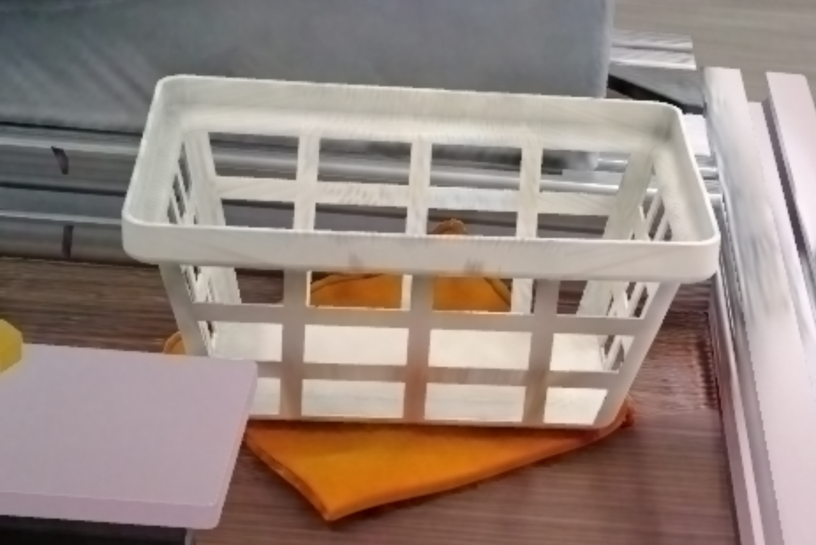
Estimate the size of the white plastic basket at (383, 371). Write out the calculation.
Physical size ≈ 14.4 cm
Edge pixels: (123, 241), (713, 274)
Size in pixels = √((713 − 123)² + (274 − 241)²) = 591 px
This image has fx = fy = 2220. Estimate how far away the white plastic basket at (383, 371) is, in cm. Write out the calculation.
Depth = focal length × physical size ÷ size in pixels = 2220 × 14.4 ÷ 591 = 54.1 cm
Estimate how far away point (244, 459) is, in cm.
57.8
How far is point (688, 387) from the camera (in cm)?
64.3
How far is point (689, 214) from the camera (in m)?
0.594
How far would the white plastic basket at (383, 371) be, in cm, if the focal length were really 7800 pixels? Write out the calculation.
Depth = focal length × physical size ÷ size in pixels = 7800 × 14.4 ÷ 591 = 190.1 cm
